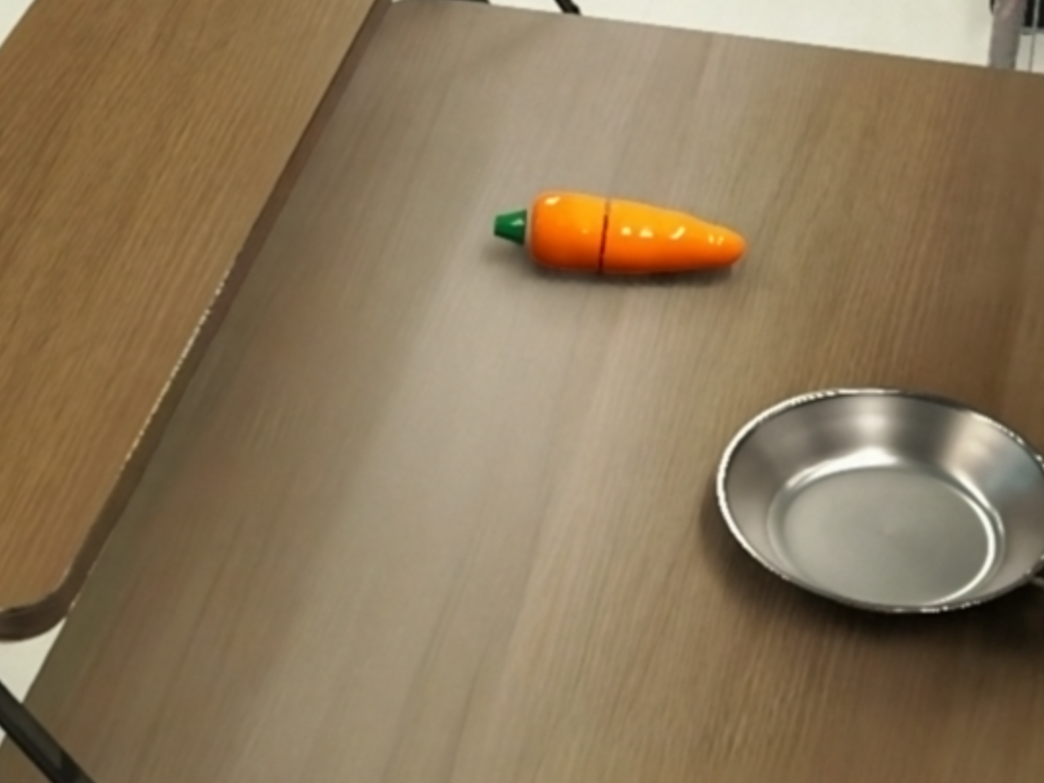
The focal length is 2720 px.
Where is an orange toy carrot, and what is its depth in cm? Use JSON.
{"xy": [572, 235], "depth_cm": 122.9}
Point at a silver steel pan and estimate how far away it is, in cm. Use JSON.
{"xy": [861, 508], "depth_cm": 111.9}
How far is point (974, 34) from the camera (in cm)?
272.4
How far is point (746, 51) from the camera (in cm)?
139.8
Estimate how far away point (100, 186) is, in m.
1.084
